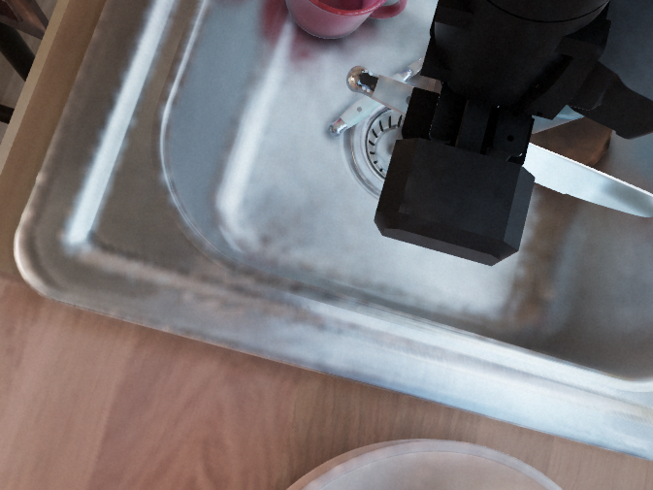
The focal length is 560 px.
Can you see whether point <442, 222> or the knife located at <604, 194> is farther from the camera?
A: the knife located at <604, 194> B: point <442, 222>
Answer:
A
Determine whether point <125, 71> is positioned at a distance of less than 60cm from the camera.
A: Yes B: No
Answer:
A
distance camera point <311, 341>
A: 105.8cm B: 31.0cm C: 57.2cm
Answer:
B
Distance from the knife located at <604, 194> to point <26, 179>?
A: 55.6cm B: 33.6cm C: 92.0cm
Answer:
B
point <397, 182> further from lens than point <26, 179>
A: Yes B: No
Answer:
B
